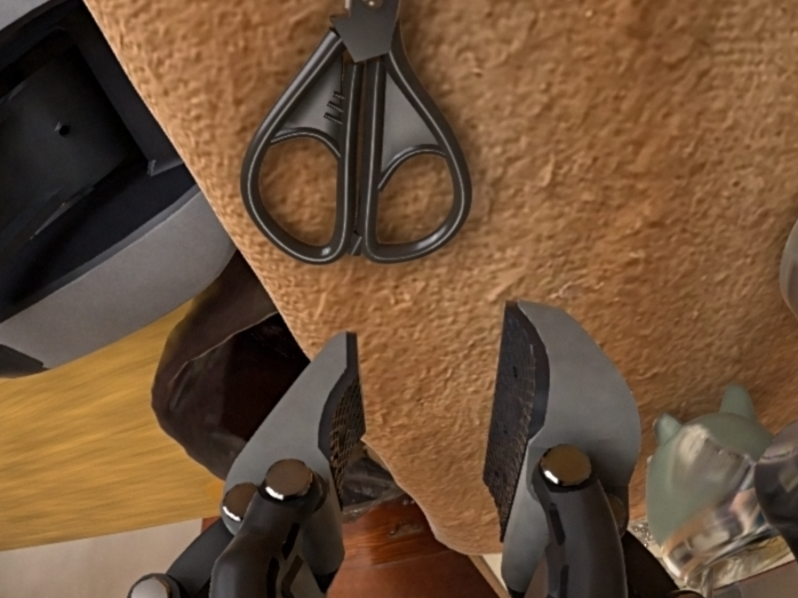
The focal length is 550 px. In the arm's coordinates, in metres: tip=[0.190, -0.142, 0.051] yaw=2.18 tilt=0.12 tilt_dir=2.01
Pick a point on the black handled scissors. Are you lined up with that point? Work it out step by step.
Black handled scissors: at (397, 92)
Going straight down, the gripper lands at: (412, 220)
Gap right in the image ≈ -0.004 m
Gap up in the image ≈ 0.045 m
Image right, in the arm's axes = (cos(yaw), sin(yaw)) = (cos(2.18), sin(2.18)) = (-0.572, 0.820)
Image up, in the arm's axes = (-sin(yaw), cos(yaw)) = (-0.820, -0.572)
Move = gap right * image right + gap up * image up = -0.004 * (-0.572, 0.820) + 0.045 * (-0.820, -0.572) = (-0.035, -0.029) m
Goal = tip + move = (0.190, -0.142) + (-0.035, -0.029) = (0.155, -0.171) m
Distance to move = sqrt((-0.035)^2 + (-0.029)^2) = 0.045 m
Lined up (within 0.02 m)? 0.045 >= 0.02, so no
